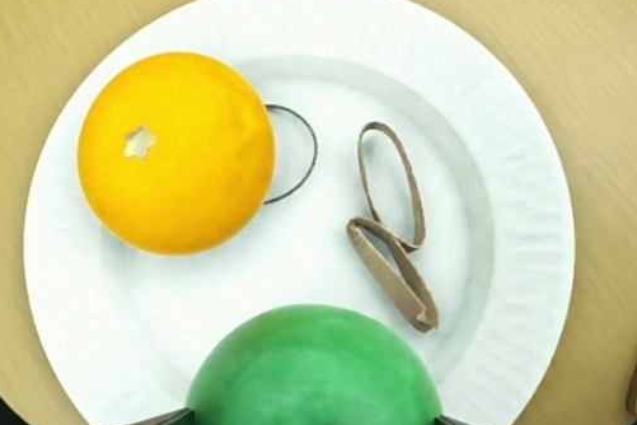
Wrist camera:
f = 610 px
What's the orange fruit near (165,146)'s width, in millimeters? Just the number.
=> 72
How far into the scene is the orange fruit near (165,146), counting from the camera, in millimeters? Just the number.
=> 194
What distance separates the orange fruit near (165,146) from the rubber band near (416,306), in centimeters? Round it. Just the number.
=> 11
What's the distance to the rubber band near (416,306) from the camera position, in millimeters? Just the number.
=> 233
